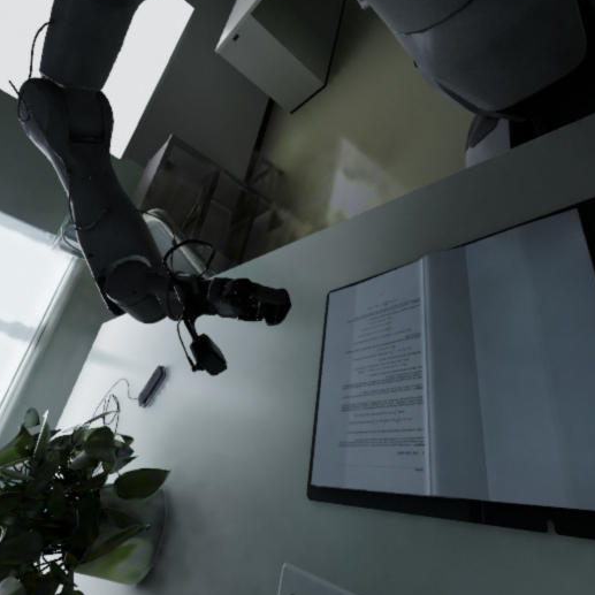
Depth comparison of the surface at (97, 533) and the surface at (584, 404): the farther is the surface at (97, 533).
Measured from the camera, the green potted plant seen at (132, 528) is 73 cm away.
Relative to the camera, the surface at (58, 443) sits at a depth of 84 cm.
